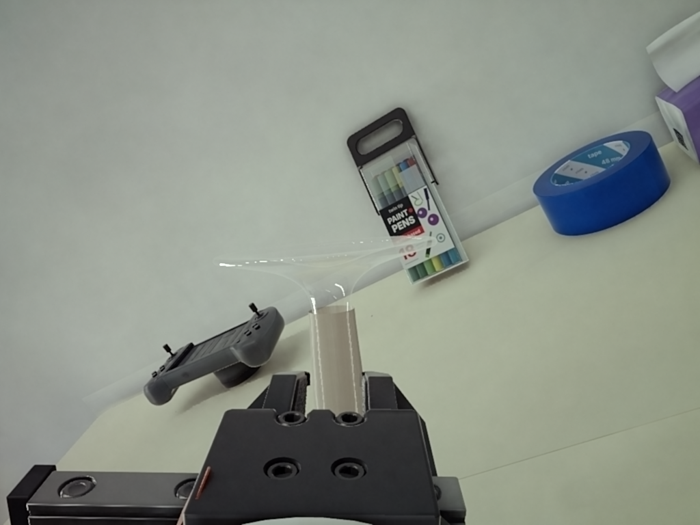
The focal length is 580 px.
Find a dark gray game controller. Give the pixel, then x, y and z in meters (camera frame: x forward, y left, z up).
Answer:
(232, 344), at (0.694, 0.140, -0.097)

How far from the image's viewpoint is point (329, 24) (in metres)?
0.664

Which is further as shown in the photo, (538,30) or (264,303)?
(264,303)

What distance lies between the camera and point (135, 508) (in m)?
0.097

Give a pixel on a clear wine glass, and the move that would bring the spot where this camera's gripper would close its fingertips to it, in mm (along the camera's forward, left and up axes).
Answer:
(334, 344), offset (-8, 1, 10)

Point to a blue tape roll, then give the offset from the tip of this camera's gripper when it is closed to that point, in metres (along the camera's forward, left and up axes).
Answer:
[602, 172], offset (0.357, -0.239, 0.118)

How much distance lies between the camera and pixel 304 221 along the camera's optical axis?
30.63 inches

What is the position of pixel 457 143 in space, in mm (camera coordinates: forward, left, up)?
(691, -127, 141)

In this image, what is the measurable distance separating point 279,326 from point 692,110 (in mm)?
489

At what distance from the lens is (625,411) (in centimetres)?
34.7

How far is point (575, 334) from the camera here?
1.439ft

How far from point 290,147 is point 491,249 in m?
0.280

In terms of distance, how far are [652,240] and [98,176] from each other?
27.35 inches

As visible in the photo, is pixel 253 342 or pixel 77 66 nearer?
pixel 253 342

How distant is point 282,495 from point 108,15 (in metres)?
0.767

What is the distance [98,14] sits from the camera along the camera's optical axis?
28.13 inches

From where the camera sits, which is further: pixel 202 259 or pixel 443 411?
pixel 202 259

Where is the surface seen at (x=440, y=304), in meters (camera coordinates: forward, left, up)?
(0.615, -0.095, -0.044)

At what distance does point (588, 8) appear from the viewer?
0.603m

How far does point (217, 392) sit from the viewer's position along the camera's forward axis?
30.31 inches

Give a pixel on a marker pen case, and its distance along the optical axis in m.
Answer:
[422, 204], 0.657 m
